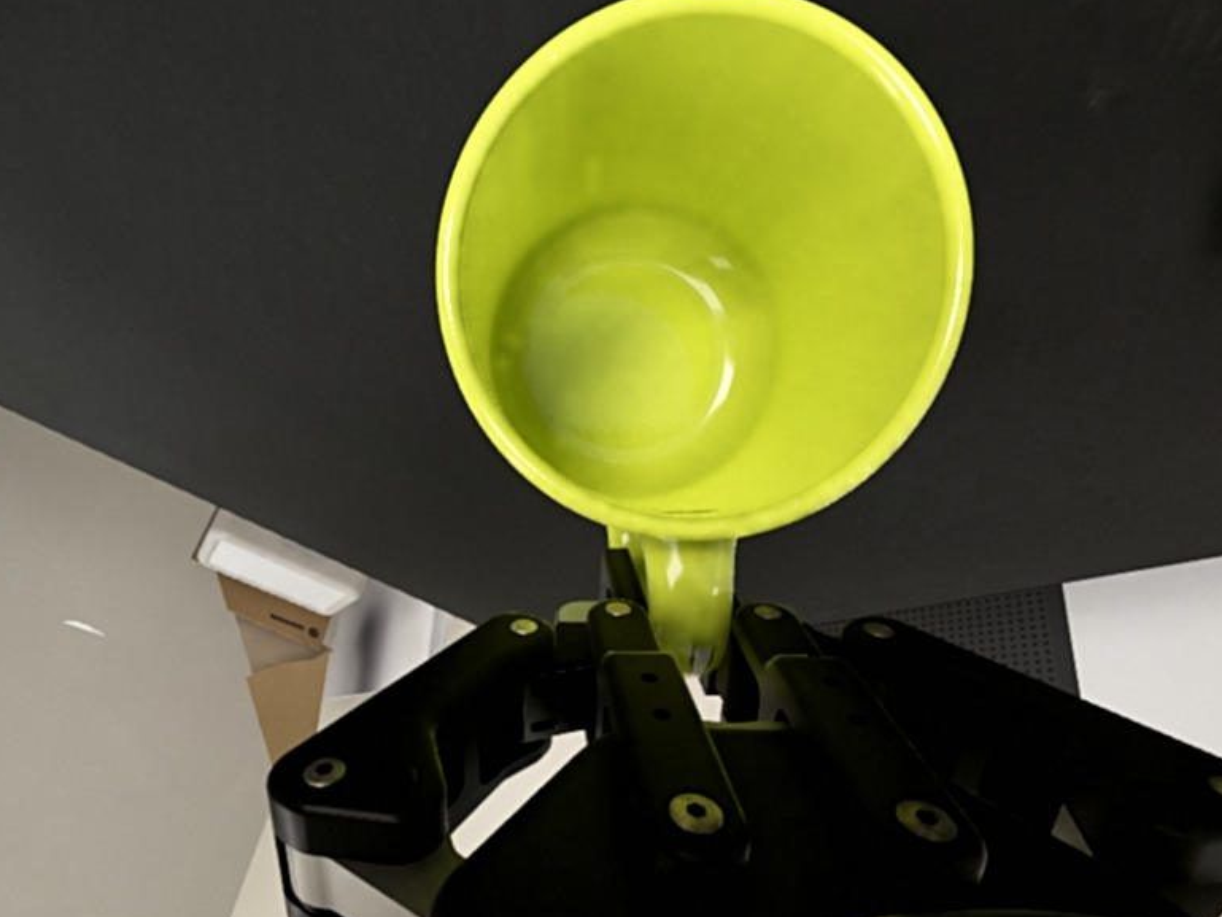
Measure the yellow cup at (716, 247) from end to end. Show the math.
True size ≈ 8.6 cm
Edges: (526, 478), (882, 47)
Size in the image = √((882 - 526)² + (478 - 47)²) = 559 px
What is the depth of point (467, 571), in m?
0.531
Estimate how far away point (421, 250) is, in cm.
26.2
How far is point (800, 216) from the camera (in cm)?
14.4
